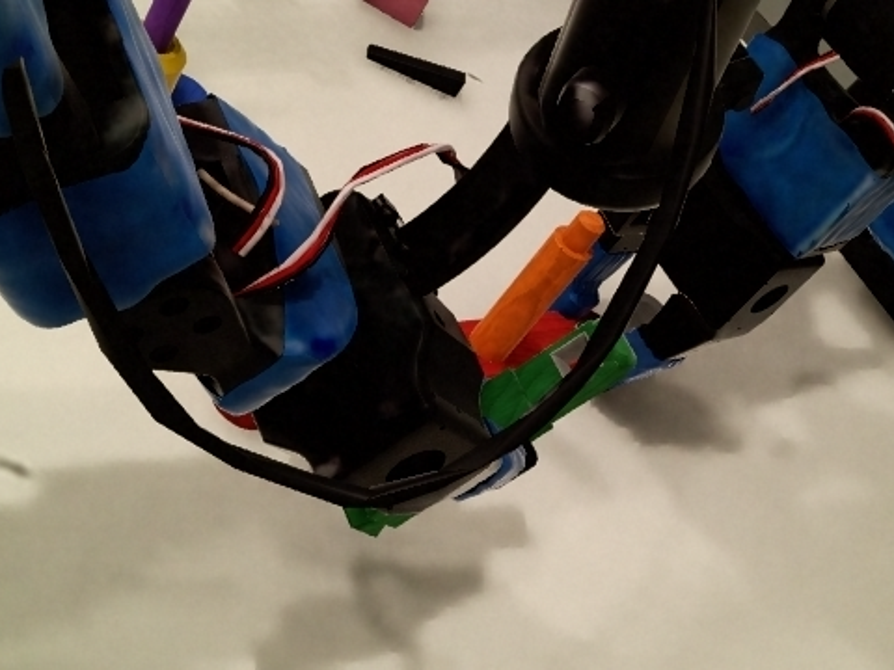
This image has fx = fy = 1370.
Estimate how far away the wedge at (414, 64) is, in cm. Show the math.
Real size ~ 4.4 cm
Endpoints: (368, 44), (463, 87)
Size in the image = sqrt((463 - 368)**2 + (87 - 44)**2) = 104 px
Depth = focal length * real size / size in the image = 1370 * 4.4 / 104 = 58.0 cm
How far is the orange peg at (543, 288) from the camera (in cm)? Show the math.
Real size ~ 1.5 cm
Endpoints: (521, 270), (556, 299)
Size in the image = sqrt((556 - 521)**2 + (299 - 270)**2) = 45 px
Depth = focal length * real size / size in the image = 1370 * 1.5 / 45 = 45.7 cm
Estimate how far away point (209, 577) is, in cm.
38.4
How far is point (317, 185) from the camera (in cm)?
51.6
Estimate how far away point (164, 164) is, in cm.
20.9
